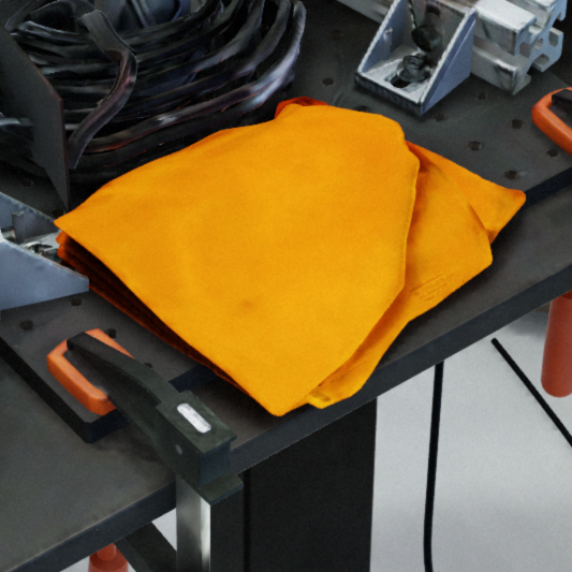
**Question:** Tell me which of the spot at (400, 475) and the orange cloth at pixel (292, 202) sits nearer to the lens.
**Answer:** the orange cloth at pixel (292, 202)

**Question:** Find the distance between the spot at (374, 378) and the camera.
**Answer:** roughly 123 cm

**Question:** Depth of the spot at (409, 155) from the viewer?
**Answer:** roughly 128 cm

